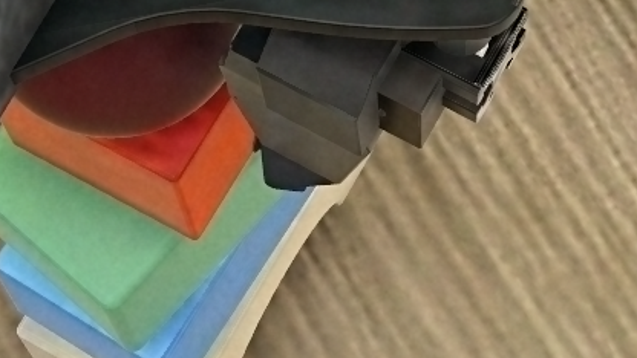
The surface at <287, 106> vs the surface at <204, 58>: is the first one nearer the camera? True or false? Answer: True.
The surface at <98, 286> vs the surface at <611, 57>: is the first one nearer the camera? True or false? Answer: True.
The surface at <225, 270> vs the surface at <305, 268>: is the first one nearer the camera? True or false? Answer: True.
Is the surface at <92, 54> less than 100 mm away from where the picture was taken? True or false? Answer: False.
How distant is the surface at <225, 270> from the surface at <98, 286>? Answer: Around 37 mm.
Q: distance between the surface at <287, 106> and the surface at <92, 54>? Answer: They're about 40 mm apart.
